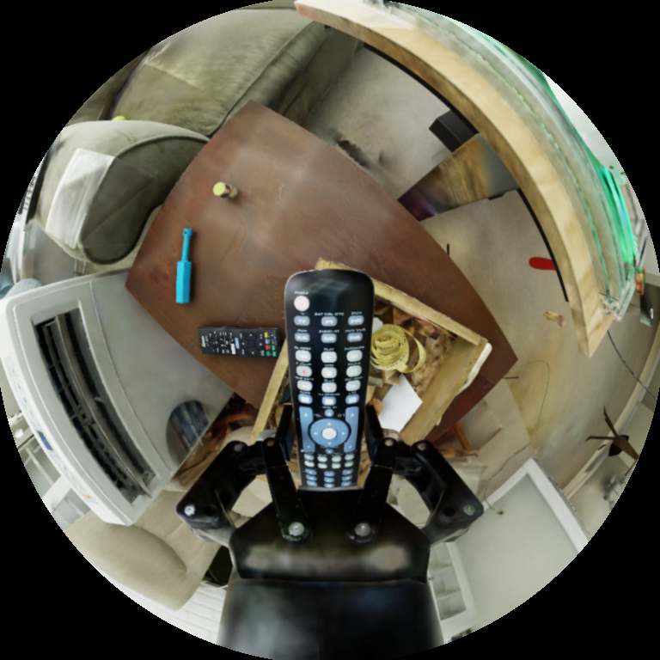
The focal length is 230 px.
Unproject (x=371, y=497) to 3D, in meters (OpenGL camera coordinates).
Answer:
(0.018, -0.071, -0.079)

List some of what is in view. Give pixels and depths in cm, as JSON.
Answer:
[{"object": "small black remote", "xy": [235, 335], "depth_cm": 31.1}, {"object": "black tv remote", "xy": [340, 319], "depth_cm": 11.9}, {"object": "yellow tape measure", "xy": [386, 348], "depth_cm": 29.3}]

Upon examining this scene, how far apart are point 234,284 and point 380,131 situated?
0.88m

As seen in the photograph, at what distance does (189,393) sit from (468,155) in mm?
699

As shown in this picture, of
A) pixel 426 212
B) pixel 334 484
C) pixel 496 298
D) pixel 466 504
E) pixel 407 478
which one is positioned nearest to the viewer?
pixel 466 504

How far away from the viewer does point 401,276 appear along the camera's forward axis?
305 mm

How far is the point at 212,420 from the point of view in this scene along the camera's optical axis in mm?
562

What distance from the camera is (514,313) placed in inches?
35.02

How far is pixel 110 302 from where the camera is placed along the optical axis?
0.28 m

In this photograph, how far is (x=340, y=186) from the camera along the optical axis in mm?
267

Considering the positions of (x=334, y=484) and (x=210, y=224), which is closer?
(x=334, y=484)

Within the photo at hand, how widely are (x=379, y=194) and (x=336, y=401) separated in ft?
0.89

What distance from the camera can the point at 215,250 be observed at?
0.29m

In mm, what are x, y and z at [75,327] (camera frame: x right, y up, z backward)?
(-441, 4, -222)

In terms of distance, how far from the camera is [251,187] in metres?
0.27

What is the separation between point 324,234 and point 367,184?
9.3 cm

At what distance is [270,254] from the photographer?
0.30m

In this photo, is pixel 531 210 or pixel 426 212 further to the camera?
pixel 426 212
